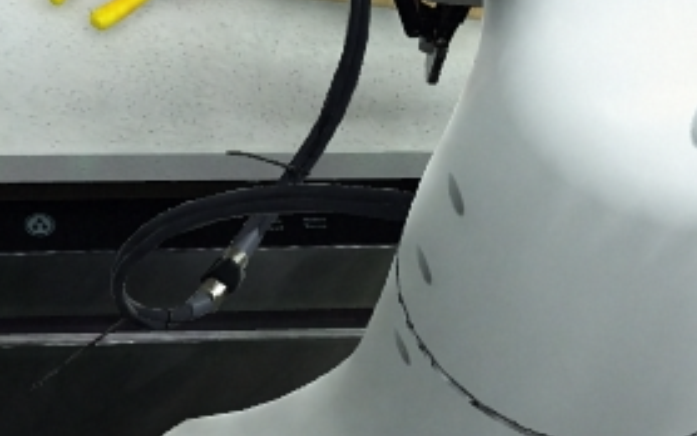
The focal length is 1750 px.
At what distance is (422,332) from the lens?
1.633 ft

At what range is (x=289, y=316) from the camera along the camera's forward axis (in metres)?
1.27

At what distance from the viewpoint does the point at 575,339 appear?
0.46 m

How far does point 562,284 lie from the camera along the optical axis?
0.45 meters

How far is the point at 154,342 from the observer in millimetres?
1244

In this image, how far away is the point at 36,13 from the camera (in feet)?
3.90

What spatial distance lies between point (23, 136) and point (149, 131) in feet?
0.27

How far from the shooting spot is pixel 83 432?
1328 millimetres

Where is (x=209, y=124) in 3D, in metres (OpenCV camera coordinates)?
(-0.092, -0.062, 1.149)

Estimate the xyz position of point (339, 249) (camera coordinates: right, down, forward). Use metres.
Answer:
(-0.006, 0.021, 1.187)

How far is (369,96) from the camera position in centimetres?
119.1

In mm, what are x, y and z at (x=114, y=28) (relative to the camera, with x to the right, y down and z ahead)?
(-161, -130, 1191)

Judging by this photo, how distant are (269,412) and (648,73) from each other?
24.7 cm

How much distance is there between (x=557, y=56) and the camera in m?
0.44
